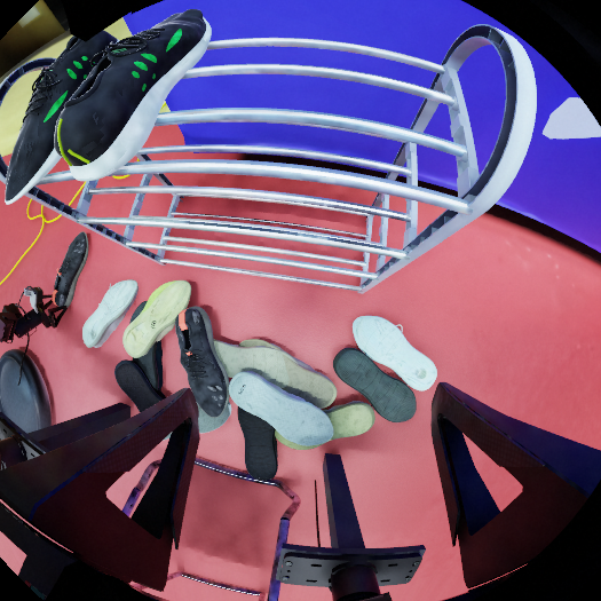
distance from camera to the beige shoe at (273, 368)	646 millimeters
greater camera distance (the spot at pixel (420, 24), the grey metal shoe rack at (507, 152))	The spot at pixel (420, 24)
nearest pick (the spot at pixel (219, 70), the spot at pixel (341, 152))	The spot at pixel (219, 70)
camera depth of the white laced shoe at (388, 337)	654 millimeters
